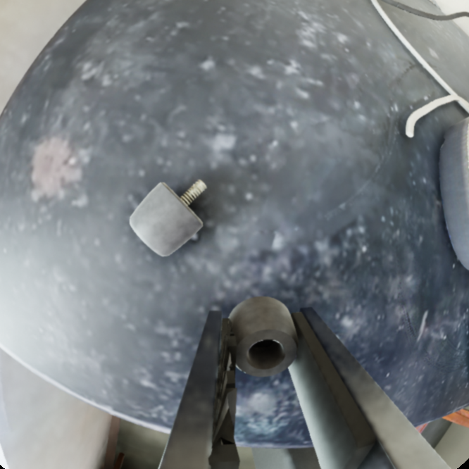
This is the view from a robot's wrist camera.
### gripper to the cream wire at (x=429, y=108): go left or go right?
right

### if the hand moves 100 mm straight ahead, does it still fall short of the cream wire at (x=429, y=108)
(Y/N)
N.

